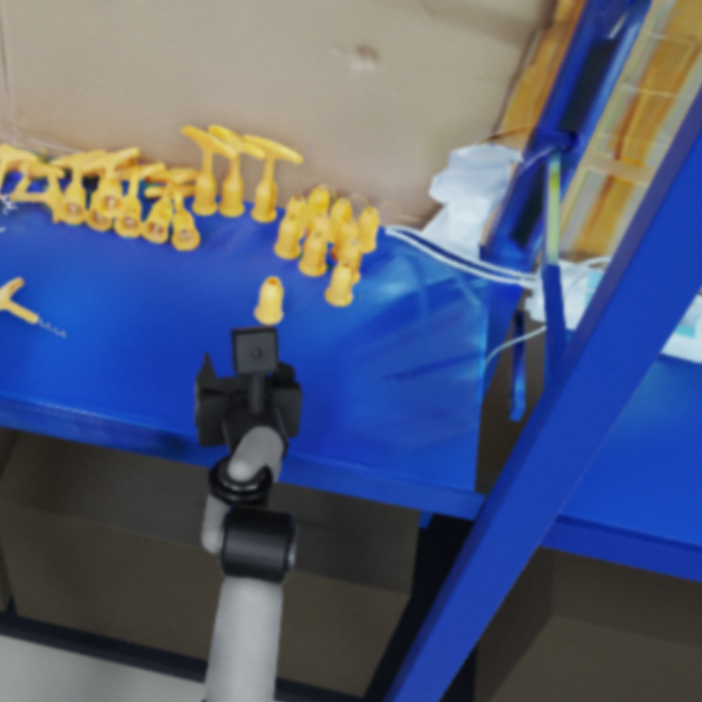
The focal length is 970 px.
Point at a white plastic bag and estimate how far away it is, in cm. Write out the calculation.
Pixel: (477, 184)
Edges: (433, 176), (497, 205)
Size in the image = sqrt((497 - 433)^2 + (205 - 176)^2) = 70 px
Real size: about 8.6 cm
Distance = focal length * real size / size in the image = 970 * 8.6 / 70 = 119.2 cm
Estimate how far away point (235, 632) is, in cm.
82.7
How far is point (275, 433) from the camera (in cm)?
90.6
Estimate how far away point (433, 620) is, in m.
1.178
